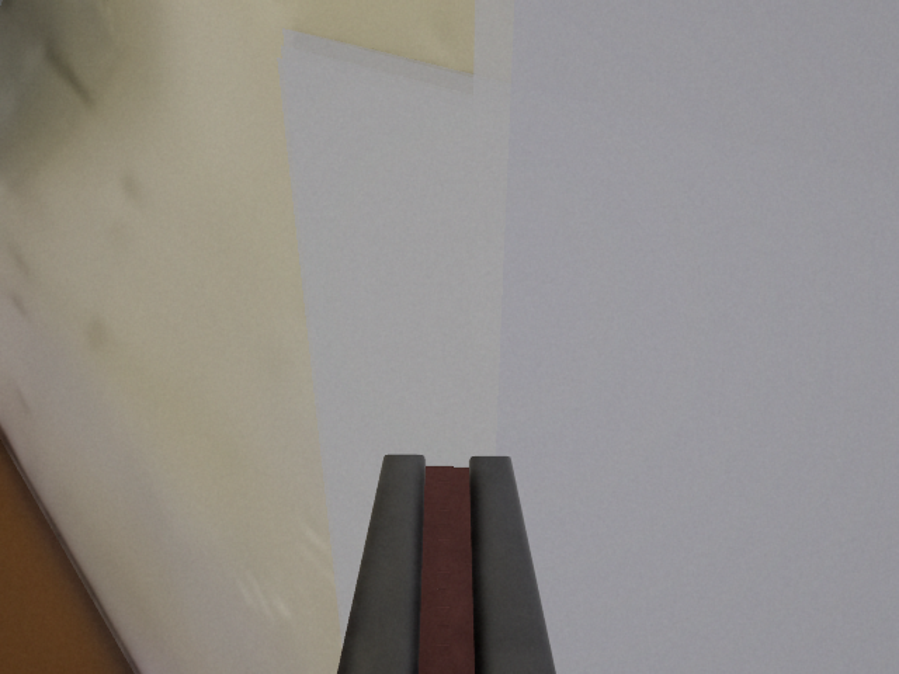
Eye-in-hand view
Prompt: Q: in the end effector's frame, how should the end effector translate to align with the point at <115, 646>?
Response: Left by 9.8 cm and down by 15.6 cm.

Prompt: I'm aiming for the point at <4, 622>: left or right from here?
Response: Left.

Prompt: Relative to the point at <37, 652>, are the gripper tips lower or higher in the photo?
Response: Higher.

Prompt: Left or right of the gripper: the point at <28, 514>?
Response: Left.

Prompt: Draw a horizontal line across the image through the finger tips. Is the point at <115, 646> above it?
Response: No.

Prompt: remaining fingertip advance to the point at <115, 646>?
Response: About 12.3 cm.

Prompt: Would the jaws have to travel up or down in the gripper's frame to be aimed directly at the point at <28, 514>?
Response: Down.

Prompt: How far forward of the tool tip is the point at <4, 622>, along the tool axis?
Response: About 12.0 cm.

